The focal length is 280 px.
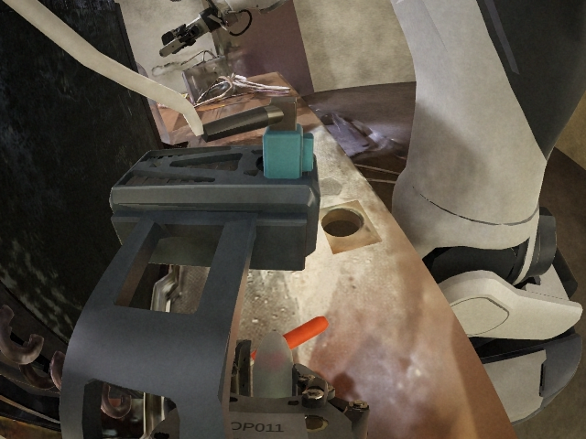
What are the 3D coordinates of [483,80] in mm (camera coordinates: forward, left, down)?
(201, -179, -131)

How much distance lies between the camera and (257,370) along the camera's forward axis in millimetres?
172

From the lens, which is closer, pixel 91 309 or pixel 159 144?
pixel 91 309

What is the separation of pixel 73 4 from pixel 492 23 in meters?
0.37

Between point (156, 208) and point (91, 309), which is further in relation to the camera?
point (156, 208)

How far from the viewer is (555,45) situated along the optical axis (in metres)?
0.14

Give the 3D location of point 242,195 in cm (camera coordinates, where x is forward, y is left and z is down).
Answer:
(7.4, 1.3, -0.6)

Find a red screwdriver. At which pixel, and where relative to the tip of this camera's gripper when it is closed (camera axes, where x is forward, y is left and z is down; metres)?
[299, 334], offset (0.048, -0.019, -0.009)

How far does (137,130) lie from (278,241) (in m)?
0.31

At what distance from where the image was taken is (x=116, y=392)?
17.2 centimetres

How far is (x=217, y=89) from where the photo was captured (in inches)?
33.43

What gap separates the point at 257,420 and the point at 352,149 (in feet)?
6.60

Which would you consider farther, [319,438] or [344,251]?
[344,251]

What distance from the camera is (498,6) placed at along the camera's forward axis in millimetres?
142

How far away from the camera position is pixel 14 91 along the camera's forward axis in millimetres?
101

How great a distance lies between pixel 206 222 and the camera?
7.2 cm

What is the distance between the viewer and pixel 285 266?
0.08 meters

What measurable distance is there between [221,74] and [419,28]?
75.3 centimetres
